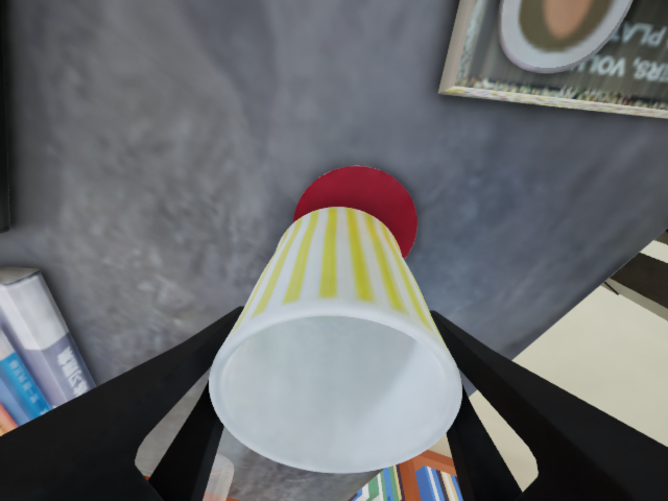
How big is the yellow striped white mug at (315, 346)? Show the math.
Actual span ≈ 8.9 cm
Edge pixels: (272, 256), (375, 469)
Span in pixels = sqrt((375 - 272)^2 + (469 - 256)^2) = 237 px
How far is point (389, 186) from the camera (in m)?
0.164
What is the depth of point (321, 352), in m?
0.142
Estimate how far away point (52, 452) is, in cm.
4.1
